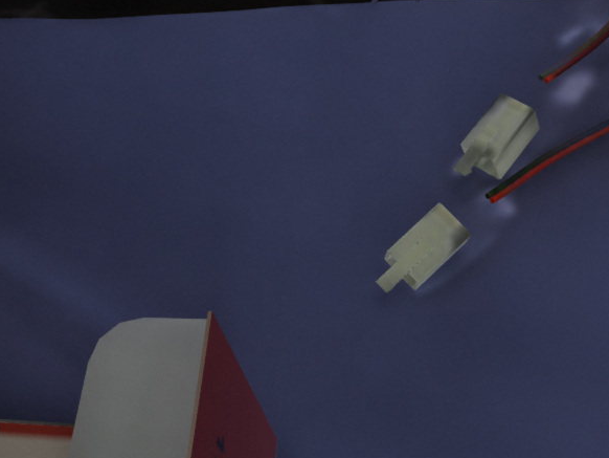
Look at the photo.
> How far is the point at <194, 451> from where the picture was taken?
102 mm
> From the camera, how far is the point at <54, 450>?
152 mm
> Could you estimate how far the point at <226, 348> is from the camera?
117 mm
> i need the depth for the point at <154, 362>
107 mm
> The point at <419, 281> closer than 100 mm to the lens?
no
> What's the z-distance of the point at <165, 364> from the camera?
107 mm
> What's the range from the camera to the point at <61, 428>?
154 mm
